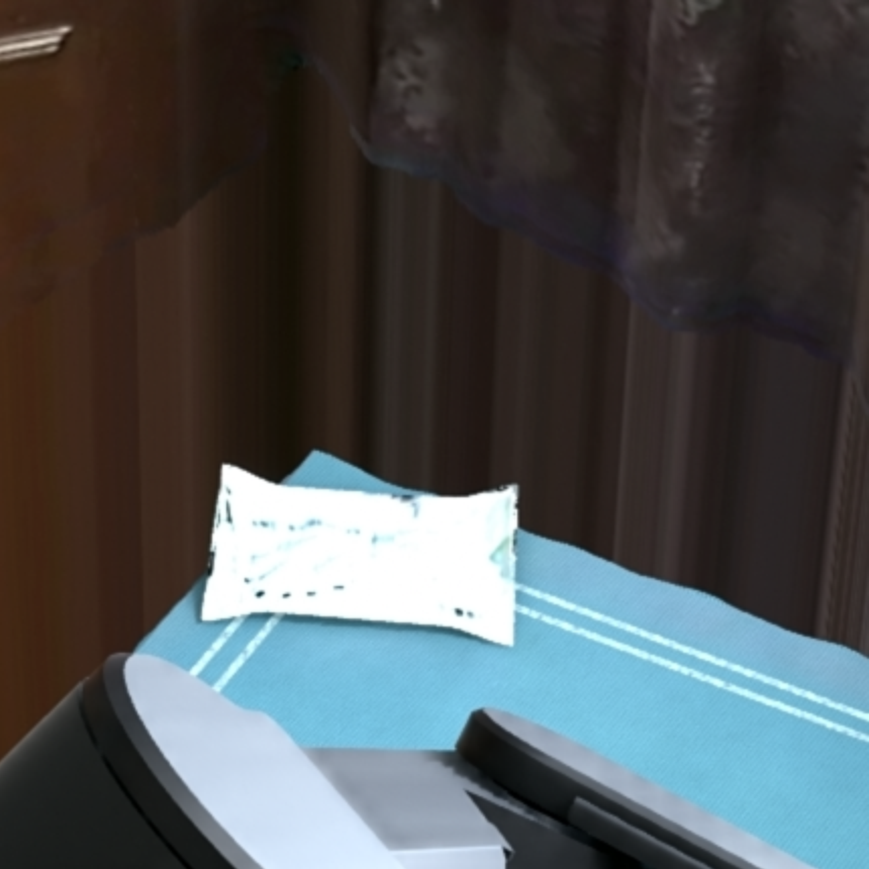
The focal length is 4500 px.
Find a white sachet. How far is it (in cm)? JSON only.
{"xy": [471, 550], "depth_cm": 218.6}
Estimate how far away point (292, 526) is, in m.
2.20
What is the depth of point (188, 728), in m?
1.21
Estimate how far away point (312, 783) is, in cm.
126.6
